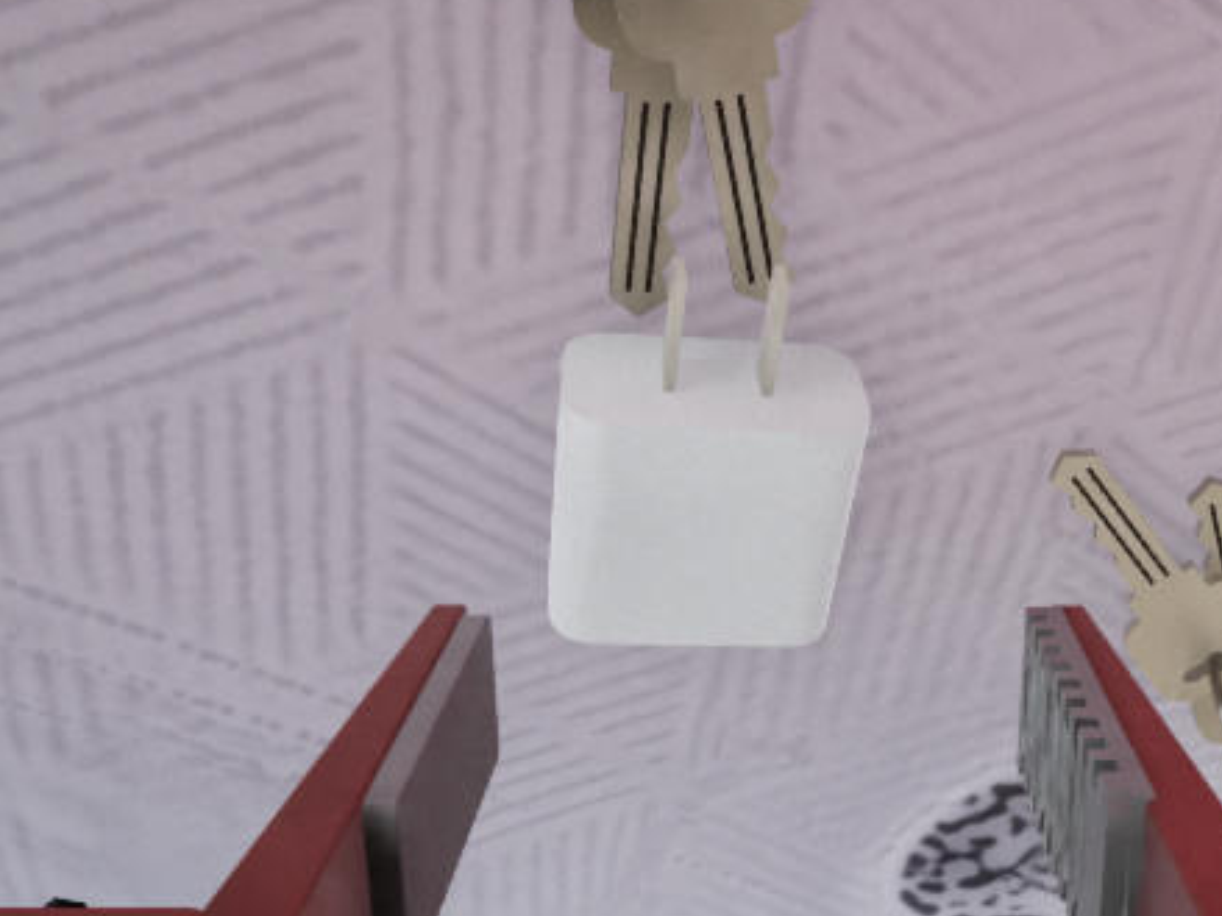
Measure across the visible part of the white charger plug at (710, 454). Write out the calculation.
True size: about 3.8 cm
Edge pixels: (556, 445), (859, 463)
Size in pixels = sqrt((859 - 556)^2 + (463 - 445)^2) = 304 px
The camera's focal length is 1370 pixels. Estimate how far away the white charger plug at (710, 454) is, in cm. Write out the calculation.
Distance from the camera = focal length * true size / size in pixels = 1370 * 3.8 / 304 = 17.1 cm
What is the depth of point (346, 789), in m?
0.117
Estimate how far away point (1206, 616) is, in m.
0.222
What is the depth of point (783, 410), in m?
0.174
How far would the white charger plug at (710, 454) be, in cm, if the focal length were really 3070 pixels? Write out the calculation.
Distance from the camera = focal length * true size / size in pixels = 3070 * 3.8 / 304 = 38.4 cm
